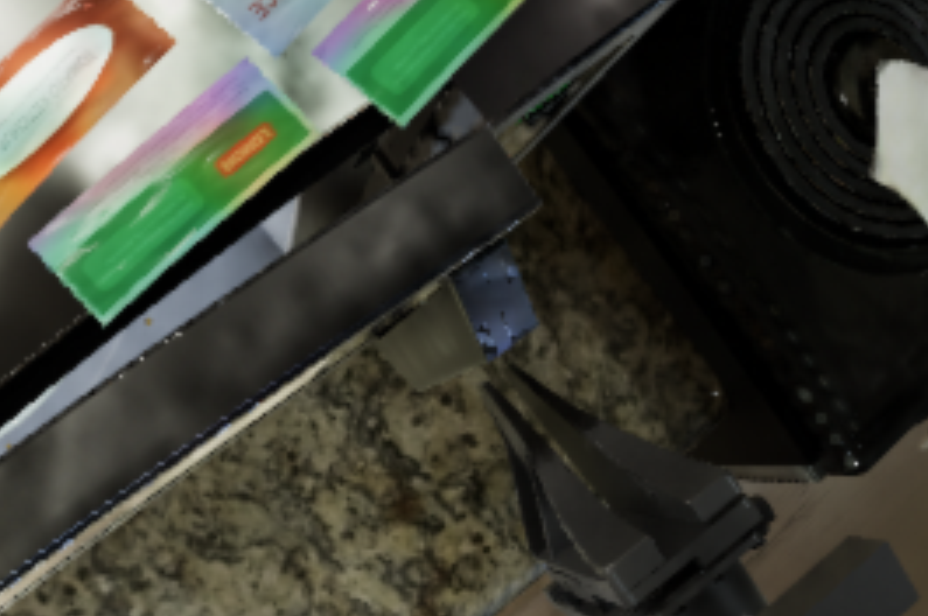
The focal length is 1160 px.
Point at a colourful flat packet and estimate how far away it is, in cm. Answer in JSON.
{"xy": [134, 197], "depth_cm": 33.0}
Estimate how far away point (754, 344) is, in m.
0.643
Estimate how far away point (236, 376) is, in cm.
33.6
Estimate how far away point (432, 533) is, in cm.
64.2
